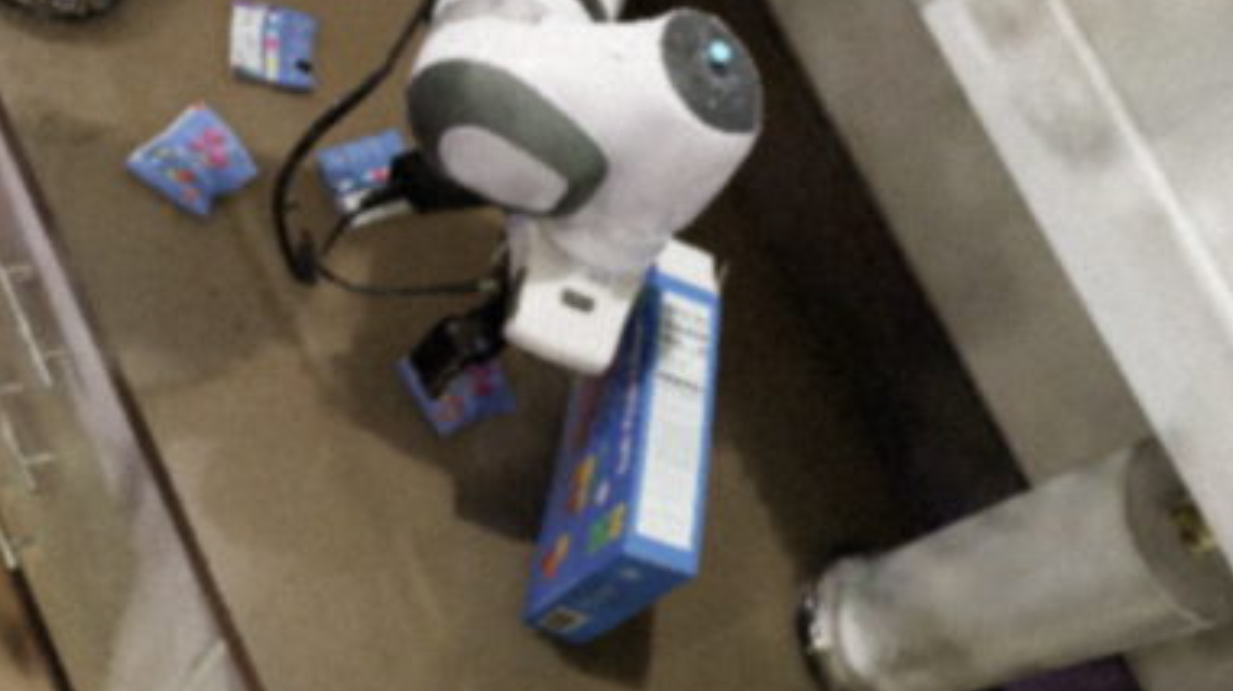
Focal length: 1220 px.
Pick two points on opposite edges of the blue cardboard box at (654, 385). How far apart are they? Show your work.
Physical size: about 27.9 cm
Edges: (601, 632), (684, 247)
Size in the image = sqrt((684 - 601)^2 + (632 - 247)^2) = 394 px
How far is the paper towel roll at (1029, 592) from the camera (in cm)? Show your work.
Physical size: about 12.3 cm
Edges: (992, 506), (1063, 668)
Size in the image = sqrt((1063 - 992)^2 + (668 - 506)^2) = 177 px
Depth = focal length * physical size / size in the image = 1220 * 12.3 / 177 = 84.8 cm
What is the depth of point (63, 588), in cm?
134.7
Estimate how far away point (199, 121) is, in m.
0.92
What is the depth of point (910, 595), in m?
0.92
